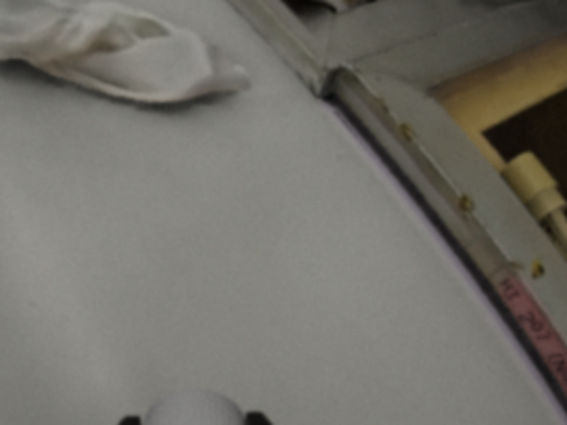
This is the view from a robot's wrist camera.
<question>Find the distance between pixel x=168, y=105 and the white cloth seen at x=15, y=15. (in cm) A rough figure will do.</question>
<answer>8</answer>
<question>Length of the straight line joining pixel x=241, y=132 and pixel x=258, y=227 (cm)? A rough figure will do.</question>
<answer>5</answer>
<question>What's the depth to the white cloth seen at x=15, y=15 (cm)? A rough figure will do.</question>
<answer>25</answer>
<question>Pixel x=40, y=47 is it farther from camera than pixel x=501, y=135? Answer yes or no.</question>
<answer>no</answer>
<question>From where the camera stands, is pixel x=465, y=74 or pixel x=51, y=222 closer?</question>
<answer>pixel x=51, y=222</answer>
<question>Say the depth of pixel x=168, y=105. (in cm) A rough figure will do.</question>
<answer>26</answer>
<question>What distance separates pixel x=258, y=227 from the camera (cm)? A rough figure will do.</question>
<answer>24</answer>
